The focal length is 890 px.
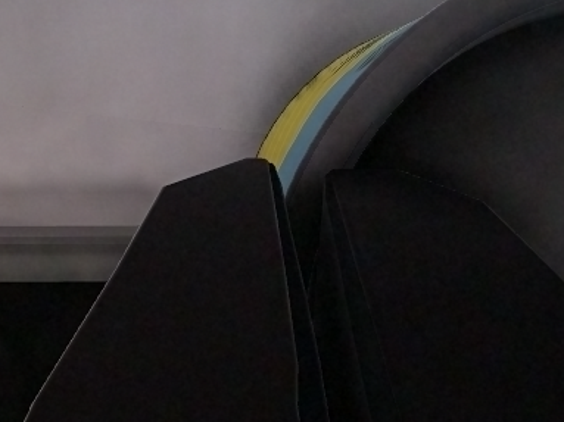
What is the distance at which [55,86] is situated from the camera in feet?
0.425

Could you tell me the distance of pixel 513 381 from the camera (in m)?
0.047

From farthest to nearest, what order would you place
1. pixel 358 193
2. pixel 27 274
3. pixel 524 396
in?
pixel 27 274
pixel 358 193
pixel 524 396

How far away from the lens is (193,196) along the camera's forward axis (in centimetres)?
6.2

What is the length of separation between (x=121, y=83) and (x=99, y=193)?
17 millimetres

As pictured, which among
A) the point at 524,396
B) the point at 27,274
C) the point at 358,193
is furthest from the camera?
the point at 27,274

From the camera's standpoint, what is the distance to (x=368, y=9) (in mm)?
132

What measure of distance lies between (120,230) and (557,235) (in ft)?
0.223

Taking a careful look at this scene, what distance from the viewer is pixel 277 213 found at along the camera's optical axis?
0.199 feet

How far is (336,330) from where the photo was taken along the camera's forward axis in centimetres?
5.9

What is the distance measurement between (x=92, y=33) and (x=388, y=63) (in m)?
0.070

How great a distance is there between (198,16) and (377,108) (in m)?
0.065

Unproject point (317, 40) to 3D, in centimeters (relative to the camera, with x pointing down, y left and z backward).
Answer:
(-2.5, -0.5, -13.2)

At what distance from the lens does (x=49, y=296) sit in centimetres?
12.6

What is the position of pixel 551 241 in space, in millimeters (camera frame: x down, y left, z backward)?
(3, -25, -84)

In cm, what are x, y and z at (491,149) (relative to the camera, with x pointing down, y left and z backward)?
(-0.6, -1.9, -8.2)

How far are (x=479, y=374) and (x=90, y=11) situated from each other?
0.320 feet

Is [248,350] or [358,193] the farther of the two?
[358,193]

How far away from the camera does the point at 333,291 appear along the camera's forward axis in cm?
6.1

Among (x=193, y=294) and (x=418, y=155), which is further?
(x=418, y=155)

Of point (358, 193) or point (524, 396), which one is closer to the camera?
point (524, 396)

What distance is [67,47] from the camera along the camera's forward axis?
129 millimetres
